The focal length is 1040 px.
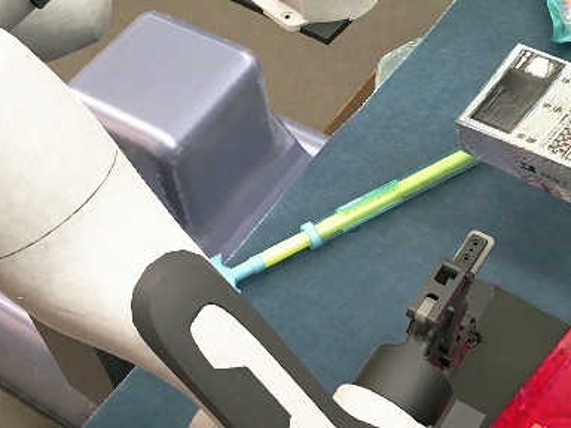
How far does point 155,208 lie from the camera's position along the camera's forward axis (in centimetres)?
61.5

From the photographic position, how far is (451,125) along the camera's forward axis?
1.250 m

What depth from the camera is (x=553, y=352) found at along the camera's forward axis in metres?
1.038

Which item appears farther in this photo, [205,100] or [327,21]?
[327,21]

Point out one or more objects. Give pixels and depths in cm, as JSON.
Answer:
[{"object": "toy hand pump", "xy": [400, 185], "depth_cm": 116.6}]

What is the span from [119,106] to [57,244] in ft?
2.418

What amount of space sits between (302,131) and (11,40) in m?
1.169

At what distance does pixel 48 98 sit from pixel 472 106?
1.612 ft

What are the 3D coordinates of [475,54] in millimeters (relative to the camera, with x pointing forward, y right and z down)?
(1320, 243, -205)

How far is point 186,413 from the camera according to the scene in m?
1.054

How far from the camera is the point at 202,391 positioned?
59.5cm

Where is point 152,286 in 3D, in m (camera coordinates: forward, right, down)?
(0.583, -0.075, 0.040)

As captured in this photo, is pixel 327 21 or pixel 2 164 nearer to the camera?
pixel 2 164

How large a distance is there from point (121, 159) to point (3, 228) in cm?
8.2

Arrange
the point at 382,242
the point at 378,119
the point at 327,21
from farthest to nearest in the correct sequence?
1. the point at 327,21
2. the point at 378,119
3. the point at 382,242

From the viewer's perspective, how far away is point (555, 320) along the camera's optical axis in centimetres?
106.5

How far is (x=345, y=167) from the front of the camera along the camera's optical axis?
1.230m

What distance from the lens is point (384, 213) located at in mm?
1181
